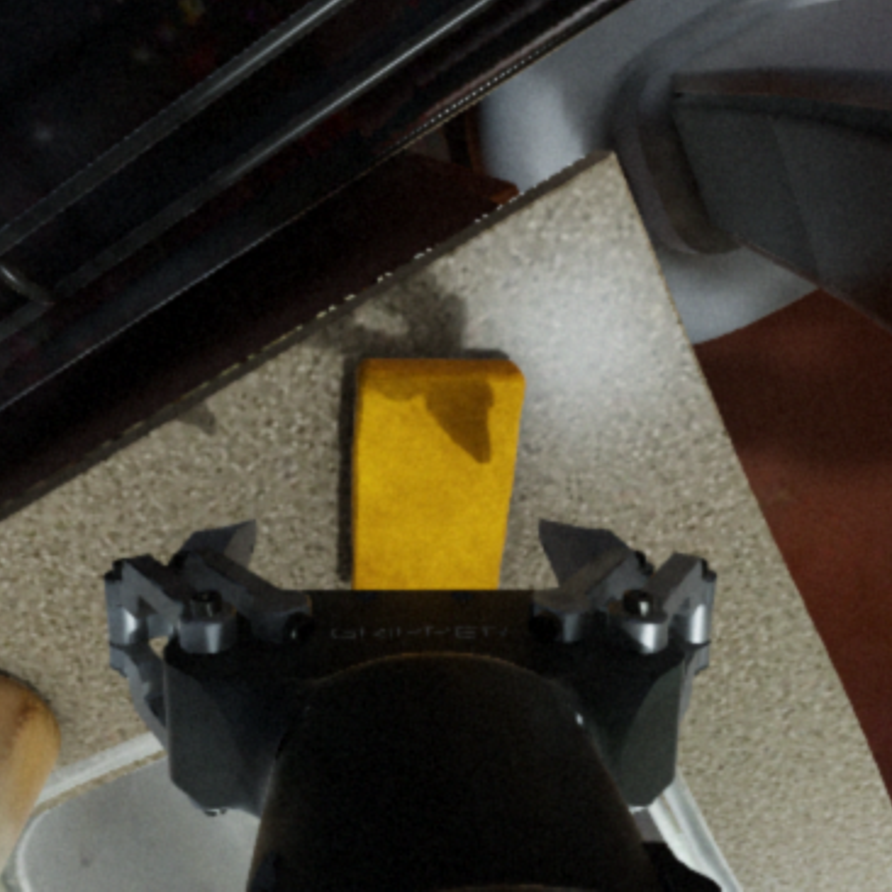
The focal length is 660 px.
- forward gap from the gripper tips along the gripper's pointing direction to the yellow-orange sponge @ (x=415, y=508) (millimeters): 27
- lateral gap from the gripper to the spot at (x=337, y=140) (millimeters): left by 21
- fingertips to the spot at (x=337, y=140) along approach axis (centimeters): 2.7
